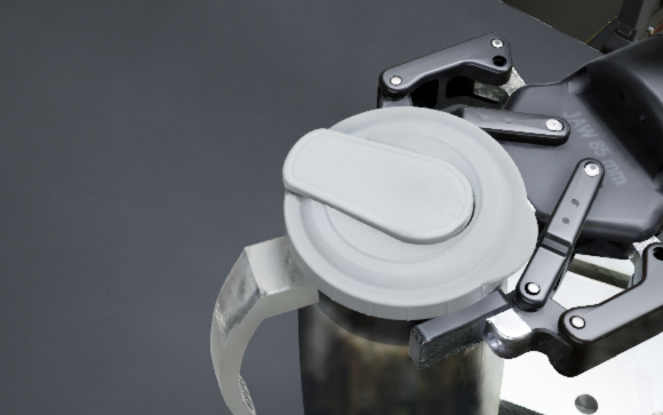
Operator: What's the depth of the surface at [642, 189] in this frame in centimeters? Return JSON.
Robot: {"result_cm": 42}
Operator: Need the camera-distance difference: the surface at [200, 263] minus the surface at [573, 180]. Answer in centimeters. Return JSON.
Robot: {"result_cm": 31}
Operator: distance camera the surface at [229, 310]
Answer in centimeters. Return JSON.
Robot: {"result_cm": 41}
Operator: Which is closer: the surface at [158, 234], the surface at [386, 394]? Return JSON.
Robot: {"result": "surface at [386, 394]"}
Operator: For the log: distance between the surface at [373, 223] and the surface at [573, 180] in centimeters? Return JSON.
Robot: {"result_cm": 8}
